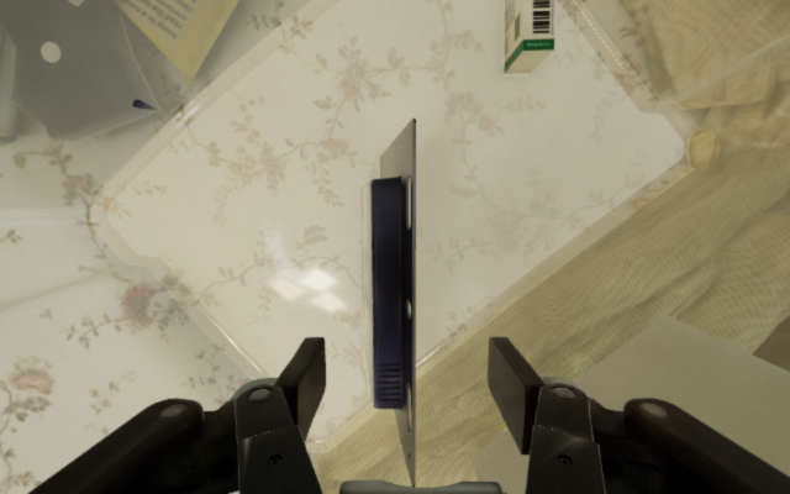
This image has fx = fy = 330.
<question>does the gripper need to shift right to line up with the small white box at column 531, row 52
Answer yes or no.</question>
<answer>Yes</answer>
<question>Give me the fingertip distance to the beige cloth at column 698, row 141. Give it in centimeters. Reply in plain English.</question>
<answer>Straight-line range from the fingertips to the beige cloth: 32.5 cm.</answer>
<question>For the fingers to point straight at point column 551, row 35, how much horizontal and vertical travel is needed? Give it in centimeters. Answer in a sentence.</question>
<answer>You point straight at point column 551, row 35 after moving 10.8 cm to the right and 18.2 cm up.</answer>
